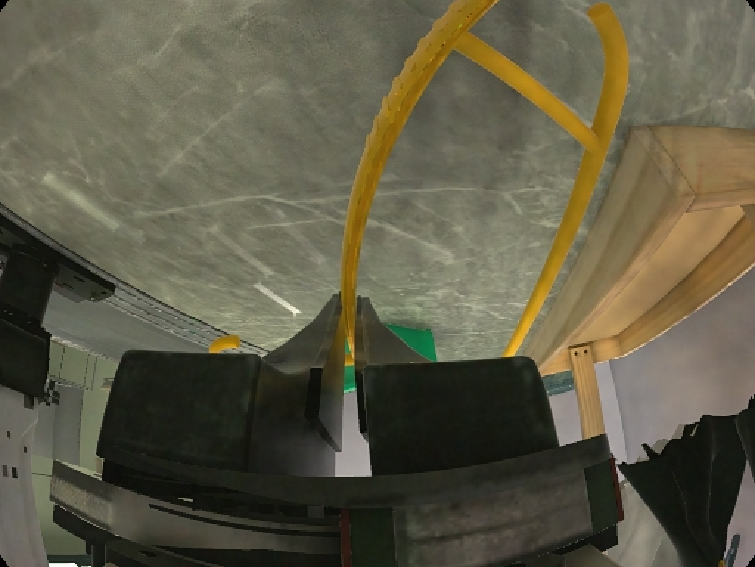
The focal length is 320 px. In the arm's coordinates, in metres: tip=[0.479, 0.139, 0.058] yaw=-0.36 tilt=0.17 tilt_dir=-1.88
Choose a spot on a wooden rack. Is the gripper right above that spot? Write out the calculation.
Wooden rack: at (642, 260)
Spot straight below the gripper: (350, 177)
Offset right in the image ≈ 0.184 m
Offset up in the image ≈ 0.000 m
Image right, in the arm's axes = (cos(yaw), sin(yaw)) = (cos(-0.36), sin(-0.36)) = (0.936, -0.352)
Image up, in the arm's axes = (-sin(yaw), cos(yaw)) = (0.352, 0.936)
Move = offset right · image right + offset up · image up = 0.184 · (0.936, -0.352) + 0.000 · (0.352, 0.936) = (0.172, -0.065) m
Target = tip + move = (0.479, 0.139) + (0.172, -0.065) = (0.651, 0.074) m
Length of the move = √(0.172² + (-0.065)²) = 0.184 m
Lined up (within 0.02 m)? 0.184 ≥ 0.02, so no
